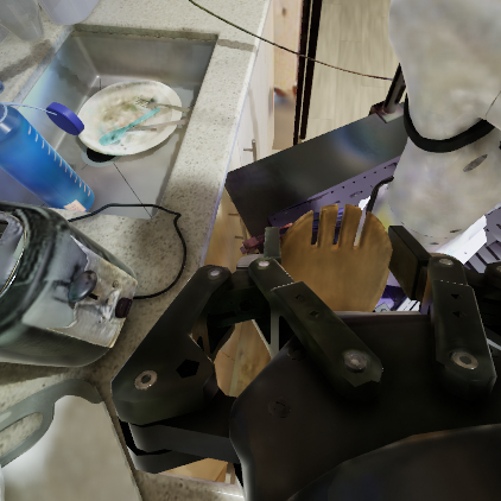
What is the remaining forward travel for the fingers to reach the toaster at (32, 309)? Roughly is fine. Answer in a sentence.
The forward distance from the fingertips along the gripper's pointing direction to the toaster at (32, 309) is 7 cm.
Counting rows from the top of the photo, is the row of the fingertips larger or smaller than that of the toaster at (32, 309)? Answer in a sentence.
The row number is smaller for the fingertips.
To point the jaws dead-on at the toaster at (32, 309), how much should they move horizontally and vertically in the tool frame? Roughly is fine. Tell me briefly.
Shift 24 cm left and 10 cm down.
